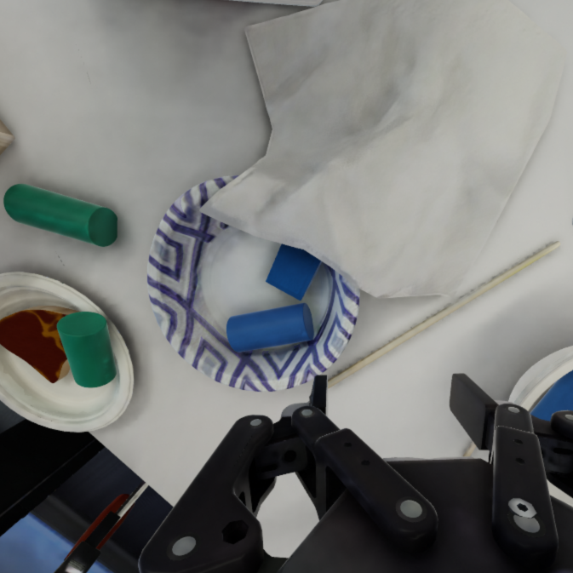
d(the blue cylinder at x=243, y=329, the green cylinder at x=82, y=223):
5.2 inches
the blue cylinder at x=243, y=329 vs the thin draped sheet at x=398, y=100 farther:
the blue cylinder
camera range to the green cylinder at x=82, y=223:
9.8 inches
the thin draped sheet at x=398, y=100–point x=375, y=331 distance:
6.1 inches
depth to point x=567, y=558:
1.7 inches
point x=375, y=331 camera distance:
9.1 inches
